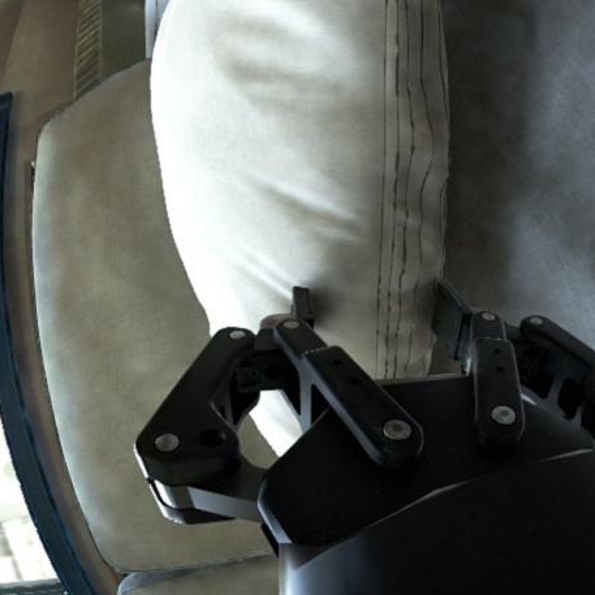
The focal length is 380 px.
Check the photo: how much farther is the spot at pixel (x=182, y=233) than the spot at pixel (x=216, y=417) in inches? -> 5.6
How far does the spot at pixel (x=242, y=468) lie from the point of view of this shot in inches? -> 3.2
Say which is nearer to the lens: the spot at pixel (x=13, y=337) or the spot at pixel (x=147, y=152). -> spot at pixel (x=147, y=152)
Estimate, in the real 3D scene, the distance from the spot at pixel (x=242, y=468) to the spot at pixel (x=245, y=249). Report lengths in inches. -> 4.1
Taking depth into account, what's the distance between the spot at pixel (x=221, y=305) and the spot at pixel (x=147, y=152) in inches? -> 16.8
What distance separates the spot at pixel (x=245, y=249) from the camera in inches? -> 6.5
